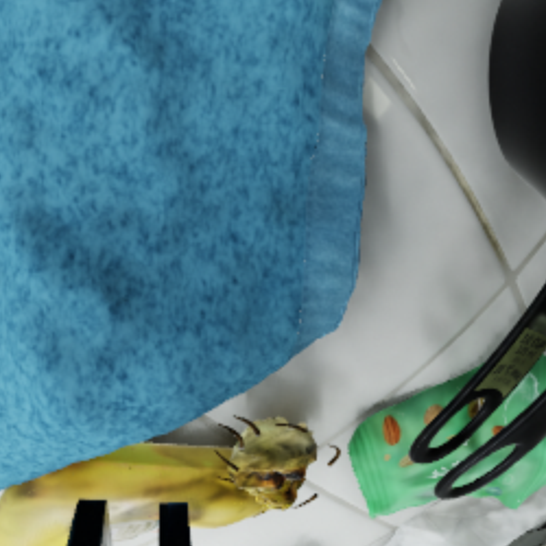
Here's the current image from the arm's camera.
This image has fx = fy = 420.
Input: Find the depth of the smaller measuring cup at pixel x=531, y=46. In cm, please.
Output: 8.1 cm
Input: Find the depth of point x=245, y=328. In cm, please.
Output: 10.1 cm
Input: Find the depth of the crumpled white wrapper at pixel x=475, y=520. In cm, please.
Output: 20.1 cm
